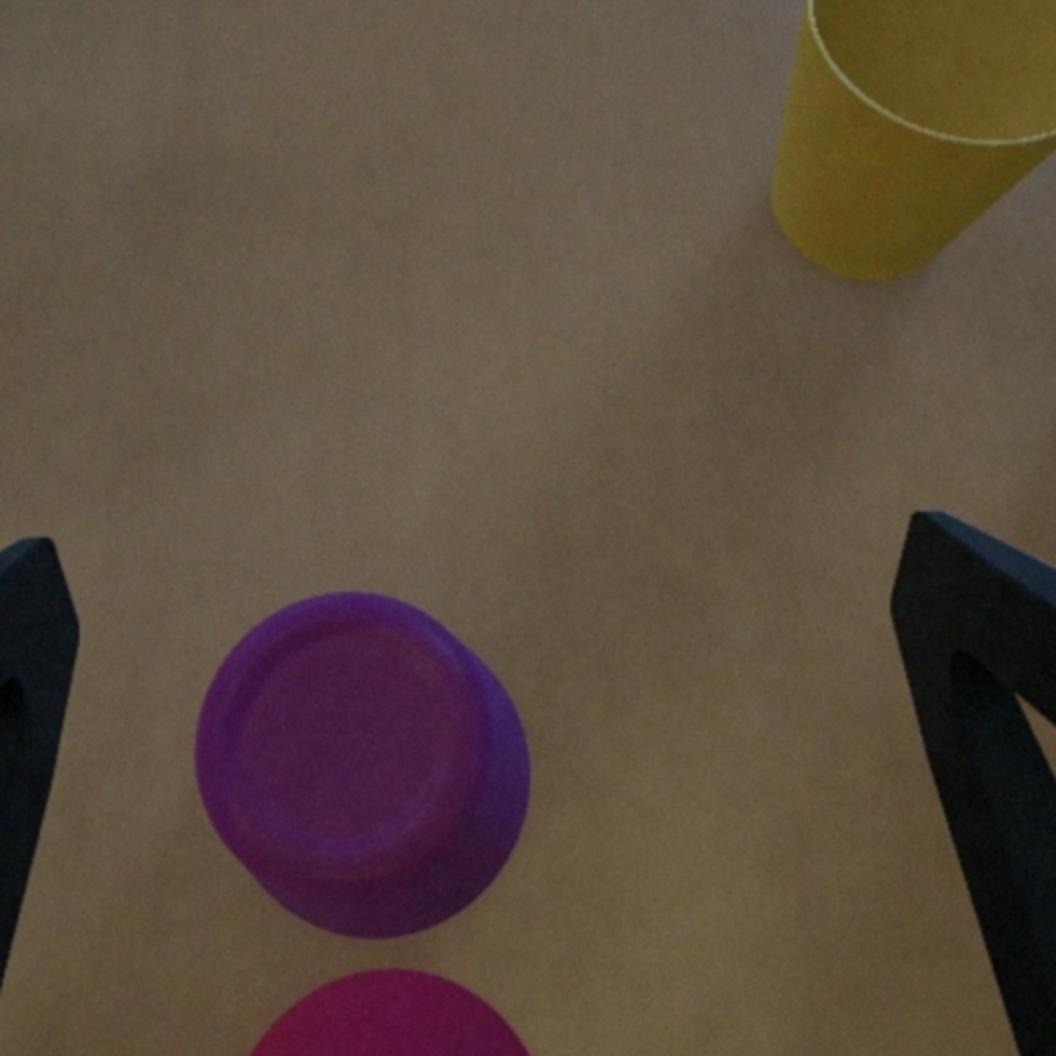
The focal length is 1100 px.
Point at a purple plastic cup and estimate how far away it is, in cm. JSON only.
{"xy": [353, 772], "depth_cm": 20.2}
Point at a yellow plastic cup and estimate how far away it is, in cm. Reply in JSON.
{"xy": [898, 162], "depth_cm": 26.9}
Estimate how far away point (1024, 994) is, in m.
0.096
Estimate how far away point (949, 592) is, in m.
0.106
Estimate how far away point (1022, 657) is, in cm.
9.3
